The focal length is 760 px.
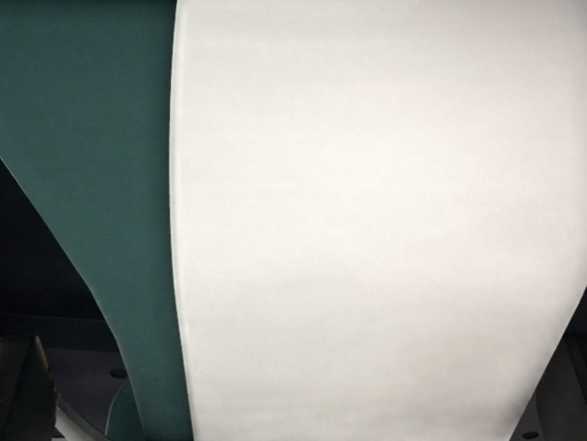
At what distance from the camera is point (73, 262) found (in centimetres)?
10.2

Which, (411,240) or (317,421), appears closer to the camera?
(411,240)

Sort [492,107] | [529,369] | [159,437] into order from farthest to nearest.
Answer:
[159,437]
[529,369]
[492,107]

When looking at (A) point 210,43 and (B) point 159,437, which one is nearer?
(A) point 210,43

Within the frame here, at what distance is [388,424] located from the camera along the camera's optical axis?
0.407ft

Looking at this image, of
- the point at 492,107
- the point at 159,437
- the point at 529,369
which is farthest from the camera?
the point at 159,437

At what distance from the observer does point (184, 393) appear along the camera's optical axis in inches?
4.90

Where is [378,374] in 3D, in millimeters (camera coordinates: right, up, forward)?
(13, -23, 113)

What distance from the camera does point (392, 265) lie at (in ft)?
0.32

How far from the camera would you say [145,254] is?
0.329ft

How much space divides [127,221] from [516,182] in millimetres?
49

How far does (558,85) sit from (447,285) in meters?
0.03

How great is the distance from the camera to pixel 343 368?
0.11 metres

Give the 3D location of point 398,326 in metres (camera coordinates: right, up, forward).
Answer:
(0.014, -0.014, 0.104)

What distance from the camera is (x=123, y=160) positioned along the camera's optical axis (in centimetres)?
9.6

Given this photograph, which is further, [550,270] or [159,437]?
[159,437]

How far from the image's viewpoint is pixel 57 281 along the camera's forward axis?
0.773 feet

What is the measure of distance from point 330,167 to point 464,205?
0.057 feet

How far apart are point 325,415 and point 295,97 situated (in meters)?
0.06

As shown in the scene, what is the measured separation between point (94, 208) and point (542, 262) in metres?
0.06

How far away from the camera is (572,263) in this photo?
3.85 inches

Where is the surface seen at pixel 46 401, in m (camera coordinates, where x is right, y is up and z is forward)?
(-0.043, -0.031, 0.131)

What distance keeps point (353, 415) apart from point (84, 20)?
0.236 feet
